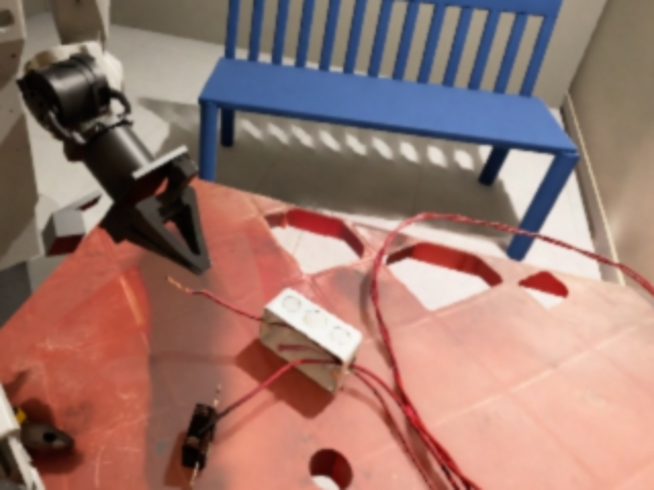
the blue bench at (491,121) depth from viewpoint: 194.1 centimetres
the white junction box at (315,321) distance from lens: 63.3 centimetres
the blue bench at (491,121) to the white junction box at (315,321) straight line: 152.1 centimetres
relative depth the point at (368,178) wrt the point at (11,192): 147.3 centimetres
